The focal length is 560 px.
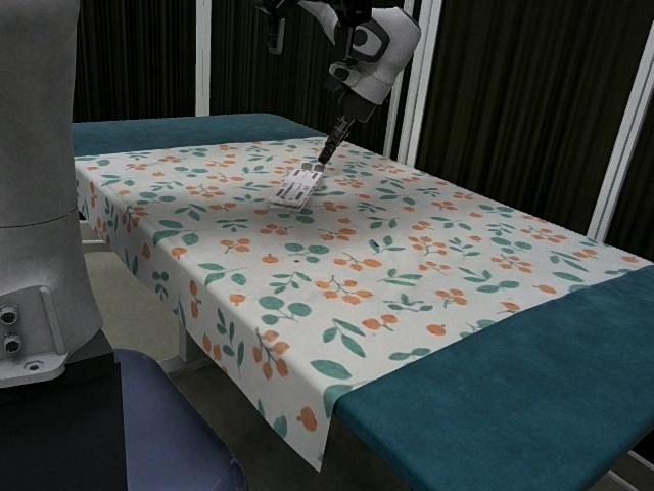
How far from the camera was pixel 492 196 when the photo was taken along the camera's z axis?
5.099 ft

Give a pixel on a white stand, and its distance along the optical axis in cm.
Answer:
(290,190), 109.7 cm

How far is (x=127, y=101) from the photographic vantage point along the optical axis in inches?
86.08

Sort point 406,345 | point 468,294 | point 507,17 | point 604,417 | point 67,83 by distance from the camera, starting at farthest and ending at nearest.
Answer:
point 507,17, point 468,294, point 406,345, point 604,417, point 67,83

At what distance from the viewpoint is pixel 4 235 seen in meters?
0.496

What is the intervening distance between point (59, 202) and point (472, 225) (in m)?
0.759

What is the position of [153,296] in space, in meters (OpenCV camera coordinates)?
(-0.654, 0.191, 2.129)

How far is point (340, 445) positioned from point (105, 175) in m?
0.920

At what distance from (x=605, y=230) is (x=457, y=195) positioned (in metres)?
0.407

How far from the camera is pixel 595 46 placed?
4.235ft

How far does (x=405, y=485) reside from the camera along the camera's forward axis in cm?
141.7

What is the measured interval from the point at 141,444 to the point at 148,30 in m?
1.634

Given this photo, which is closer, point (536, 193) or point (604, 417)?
point (604, 417)

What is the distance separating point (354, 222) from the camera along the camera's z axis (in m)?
1.022

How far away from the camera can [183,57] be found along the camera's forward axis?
86.09 inches

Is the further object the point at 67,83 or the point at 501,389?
the point at 501,389

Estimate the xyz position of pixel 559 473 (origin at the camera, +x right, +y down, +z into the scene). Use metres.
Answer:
(0.210, 0.205, 0.510)

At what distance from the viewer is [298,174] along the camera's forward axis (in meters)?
1.196
